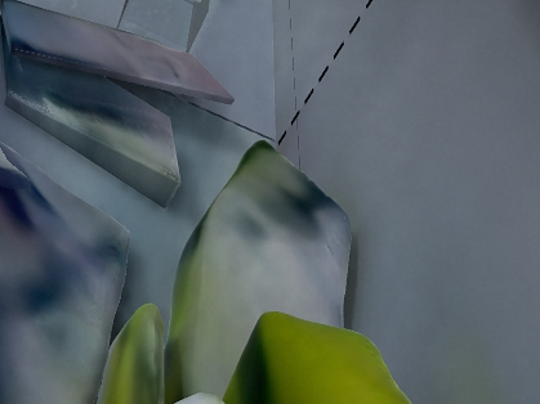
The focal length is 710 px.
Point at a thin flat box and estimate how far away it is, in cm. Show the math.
Pixel: (50, 35)
Edges: (4, 24), (230, 94)
Apparent size = √((230 − 4)² + (94 − 24)²) = 237 px
Physical size ≈ 18.3 cm
Distance = focal length × physical size / apparent size = 710 × 18.3 / 237 = 54.8 cm
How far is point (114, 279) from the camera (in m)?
0.42
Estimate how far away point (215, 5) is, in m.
0.79
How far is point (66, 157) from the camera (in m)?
0.51
